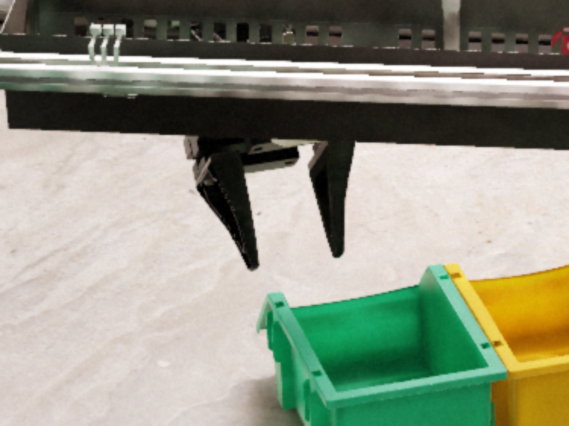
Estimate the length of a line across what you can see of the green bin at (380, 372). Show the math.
True size ≈ 15.3 cm
Edges: (267, 344), (491, 344)
Size in the image = 491 - 267 = 224 px
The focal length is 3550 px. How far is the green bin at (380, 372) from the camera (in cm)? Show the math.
Depth = focal length * true size / size in the image = 3550 * 15.3 / 224 = 242.5 cm
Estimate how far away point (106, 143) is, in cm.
268.0
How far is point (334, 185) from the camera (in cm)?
228.8
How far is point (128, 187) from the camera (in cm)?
262.1
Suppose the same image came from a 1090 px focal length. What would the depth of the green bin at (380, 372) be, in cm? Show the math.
Depth = focal length * true size / size in the image = 1090 * 15.3 / 224 = 74.5 cm
